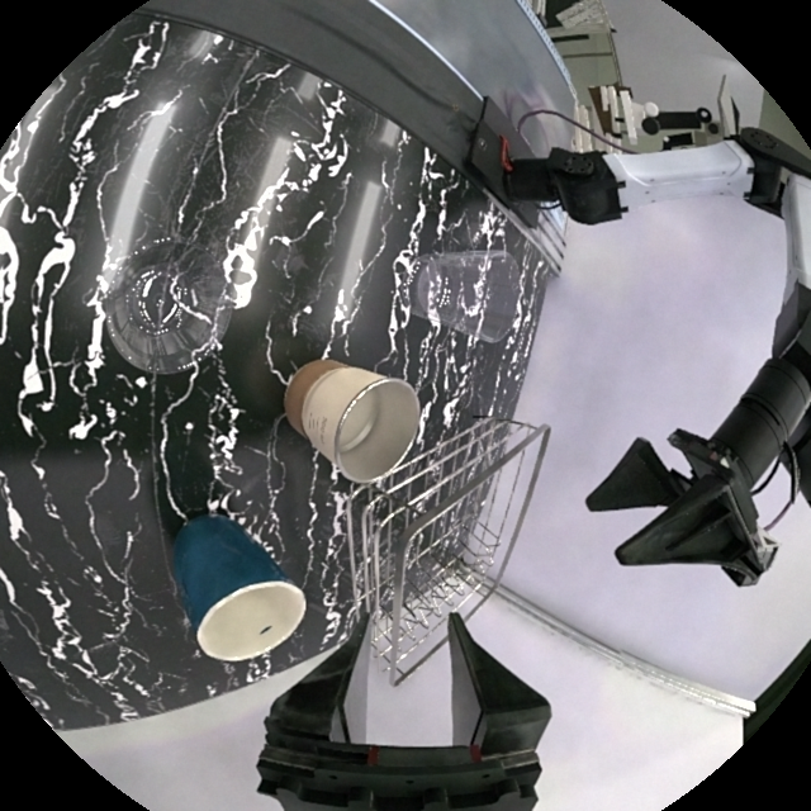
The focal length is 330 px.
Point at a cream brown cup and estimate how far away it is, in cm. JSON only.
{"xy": [349, 404], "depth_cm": 19.8}
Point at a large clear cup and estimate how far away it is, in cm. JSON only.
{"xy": [466, 299], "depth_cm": 25.1}
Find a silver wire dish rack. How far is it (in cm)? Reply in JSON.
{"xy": [480, 478], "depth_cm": 31.5}
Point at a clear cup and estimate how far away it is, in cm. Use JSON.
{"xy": [189, 309], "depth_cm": 16.2}
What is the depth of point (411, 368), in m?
0.360
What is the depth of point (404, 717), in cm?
36.5
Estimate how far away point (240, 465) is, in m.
0.244
